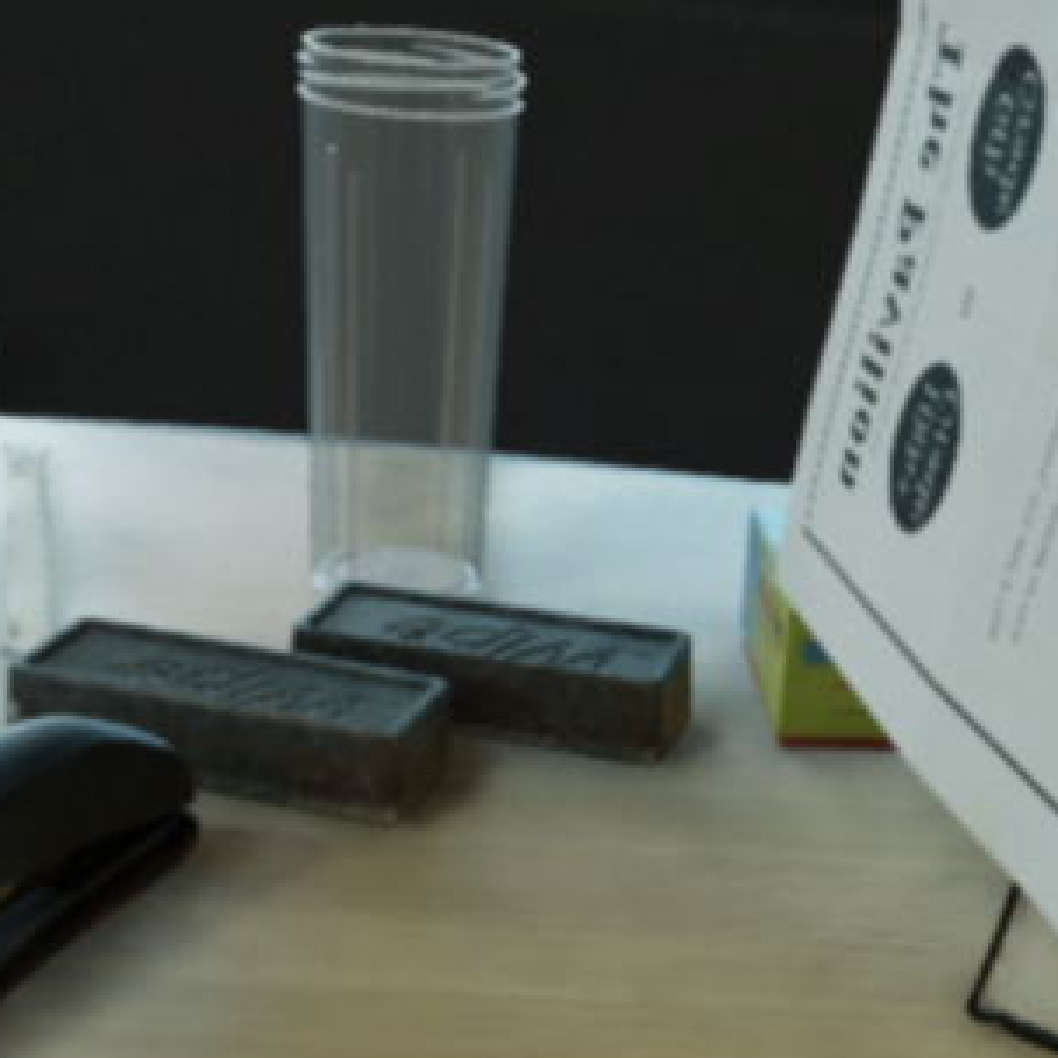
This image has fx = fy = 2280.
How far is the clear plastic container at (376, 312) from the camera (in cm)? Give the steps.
Actual size ≈ 6.9 cm
Opposite edges: (307, 312), (501, 312)
Apparent size = 501 − 307 = 194 px
Distance = focal length × actual size ÷ apparent size = 2280 × 6.9 ÷ 194 = 81.1 cm
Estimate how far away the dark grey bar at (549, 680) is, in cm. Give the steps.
Actual size ≈ 13.3 cm
Opposite edges: (290, 640), (691, 702)
Apparent size = √((691 − 290)² + (702 − 640)²) = 406 px
Distance = focal length × actual size ÷ apparent size = 2280 × 13.3 ÷ 406 = 74.7 cm
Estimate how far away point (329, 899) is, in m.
0.643
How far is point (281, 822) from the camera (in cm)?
68.3
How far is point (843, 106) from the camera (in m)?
1.929
